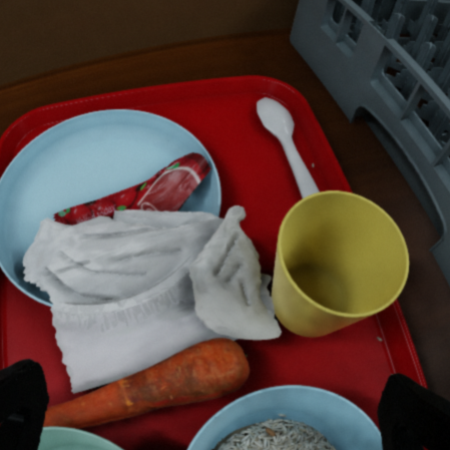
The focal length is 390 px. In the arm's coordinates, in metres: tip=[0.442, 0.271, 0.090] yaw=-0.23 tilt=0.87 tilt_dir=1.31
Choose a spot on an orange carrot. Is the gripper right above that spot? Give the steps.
Orange carrot: pixel (180, 378)
Spot straight below the gripper: (205, 417)
Offset right in the image: about -0.015 m
Offset up in the image: about 0.021 m
Image right, in the arm's axes = (cos(yaw), sin(yaw)) = (cos(-0.23), sin(-0.23)) = (0.974, -0.228)
Image up, in the arm's axes = (-sin(yaw), cos(yaw)) = (0.228, 0.974)
Move = offset right * image right + offset up * image up = -0.015 * (0.974, -0.228) + 0.021 * (0.228, 0.974) = (-0.010, 0.024) m
Goal = tip + move = (0.442, 0.271) + (-0.010, 0.024) = (0.432, 0.295) m
Length of the move = sqrt((-0.010)^2 + 0.024^2) = 0.026 m
Lined up (within 0.02 m)? 0.026 >= 0.02, so no
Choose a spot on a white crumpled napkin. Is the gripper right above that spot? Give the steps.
White crumpled napkin: pixel (219, 263)
Spot straight below the gripper: (205, 417)
Offset right in the image: about 0.003 m
Offset up in the image: about 0.096 m
Image right, in the arm's axes = (cos(yaw), sin(yaw)) = (cos(-0.23), sin(-0.23)) = (0.974, -0.228)
Image up, in the arm's axes = (-sin(yaw), cos(yaw)) = (0.228, 0.974)
Move = offset right * image right + offset up * image up = 0.003 * (0.974, -0.228) + 0.096 * (0.228, 0.974) = (0.025, 0.093) m
Goal = tip + move = (0.442, 0.271) + (0.025, 0.093) = (0.467, 0.364) m
Length of the move = sqrt(0.025^2 + 0.093^2) = 0.096 m
Lined up (within 0.02 m)? 0.096 >= 0.02, so no
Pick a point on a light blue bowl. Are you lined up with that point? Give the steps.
Light blue bowl: pixel (360, 448)
Spot straight below the gripper: (205, 417)
Offset right in the image: about 0.094 m
Offset up in the image: about -0.021 m
Image right, in the arm's axes = (cos(yaw), sin(yaw)) = (cos(-0.23), sin(-0.23)) = (0.974, -0.228)
Image up, in the arm's axes = (-sin(yaw), cos(yaw)) = (0.228, 0.974)
Move = offset right * image right + offset up * image up = 0.094 * (0.974, -0.228) + (-0.021) * (0.228, 0.974) = (0.087, -0.042) m
Goal = tip + move = (0.442, 0.271) + (0.087, -0.042) = (0.529, 0.229) m
Length of the move = sqrt(0.087^2 + (-0.042)^2) = 0.097 m
Lined up (within 0.02 m)? 0.097 >= 0.02, so no
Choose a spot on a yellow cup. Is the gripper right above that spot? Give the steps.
Yellow cup: pixel (349, 244)
Spot straight below the gripper: (205, 417)
Offset right in the image: about 0.088 m
Offset up in the image: about 0.110 m
Image right, in the arm's axes = (cos(yaw), sin(yaw)) = (cos(-0.23), sin(-0.23)) = (0.974, -0.228)
Image up, in the arm's axes = (-sin(yaw), cos(yaw)) = (0.228, 0.974)
Move = offset right * image right + offset up * image up = 0.088 * (0.974, -0.228) + 0.110 * (0.228, 0.974) = (0.111, 0.087) m
Goal = tip + move = (0.442, 0.271) + (0.111, 0.087) = (0.553, 0.358) m
Length of the move = sqrt(0.111^2 + 0.087^2) = 0.141 m
Lined up (within 0.02 m)? 0.141 >= 0.02, so no
